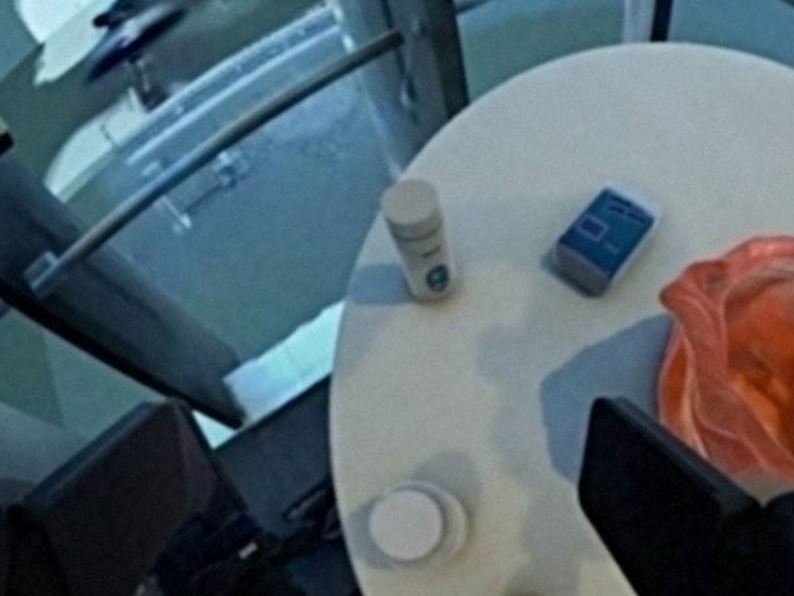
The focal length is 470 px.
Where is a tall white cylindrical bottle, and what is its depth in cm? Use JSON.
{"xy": [424, 251], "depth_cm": 34.1}
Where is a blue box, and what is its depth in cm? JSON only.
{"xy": [618, 231], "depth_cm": 36.1}
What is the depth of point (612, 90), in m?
0.49
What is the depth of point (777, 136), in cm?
40.2
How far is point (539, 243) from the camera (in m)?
0.41
